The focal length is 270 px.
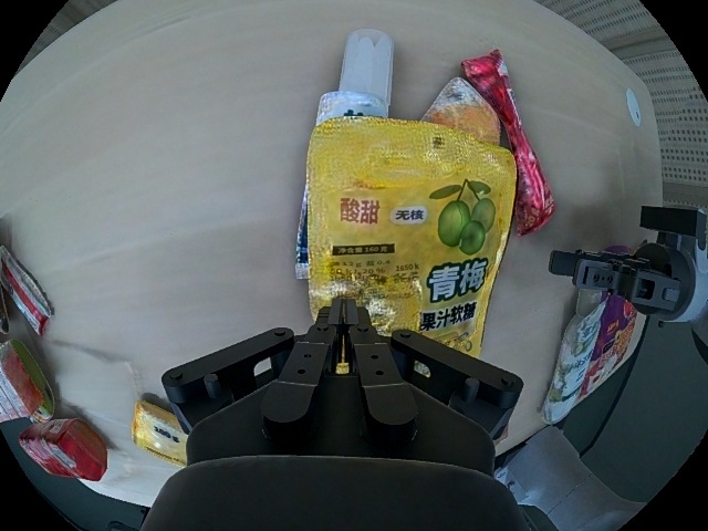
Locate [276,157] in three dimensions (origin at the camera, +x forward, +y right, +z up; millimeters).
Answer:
(177, -56, 77)

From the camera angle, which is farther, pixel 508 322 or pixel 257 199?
pixel 508 322

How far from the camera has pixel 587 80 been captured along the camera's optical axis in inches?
8.28

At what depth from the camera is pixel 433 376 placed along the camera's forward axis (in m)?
0.093

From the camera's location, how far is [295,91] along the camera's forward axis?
167 mm

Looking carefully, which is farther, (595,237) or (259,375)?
(595,237)

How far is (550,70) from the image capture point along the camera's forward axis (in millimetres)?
198

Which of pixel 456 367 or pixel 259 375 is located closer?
pixel 456 367

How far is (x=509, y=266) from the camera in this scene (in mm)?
239

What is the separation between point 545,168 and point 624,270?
0.139 metres

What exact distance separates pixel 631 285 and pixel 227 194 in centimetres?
31.3

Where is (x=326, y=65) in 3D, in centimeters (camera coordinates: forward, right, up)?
(16.5, -2.1, 15.3)

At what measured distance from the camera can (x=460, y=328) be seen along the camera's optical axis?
22.0 cm

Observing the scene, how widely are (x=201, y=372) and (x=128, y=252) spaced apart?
6.60 inches

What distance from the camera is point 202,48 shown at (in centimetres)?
14.0

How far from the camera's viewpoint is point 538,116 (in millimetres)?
208

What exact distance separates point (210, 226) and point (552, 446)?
598mm
